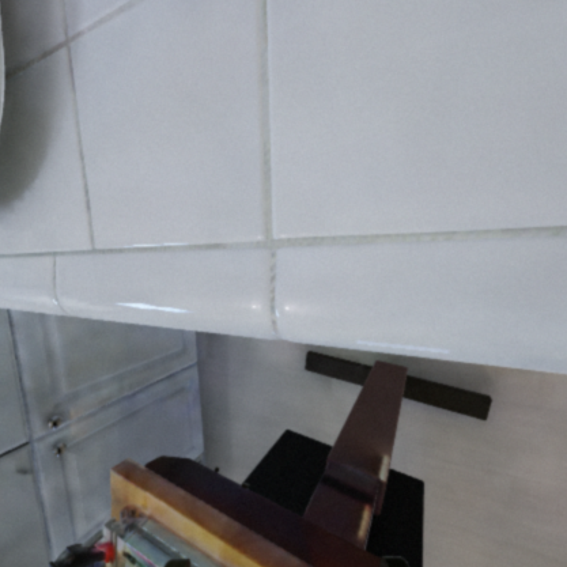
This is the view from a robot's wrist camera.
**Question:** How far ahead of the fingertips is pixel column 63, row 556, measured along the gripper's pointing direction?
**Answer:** 17.9 centimetres

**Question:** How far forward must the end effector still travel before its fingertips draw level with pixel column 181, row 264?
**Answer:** 7.6 centimetres

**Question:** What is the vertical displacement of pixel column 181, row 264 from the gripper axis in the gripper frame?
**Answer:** up 8.1 centimetres

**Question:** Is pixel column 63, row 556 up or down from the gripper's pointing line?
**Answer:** down

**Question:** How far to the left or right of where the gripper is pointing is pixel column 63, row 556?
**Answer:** left 23.3 centimetres

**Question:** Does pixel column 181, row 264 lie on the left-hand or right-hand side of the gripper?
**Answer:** left

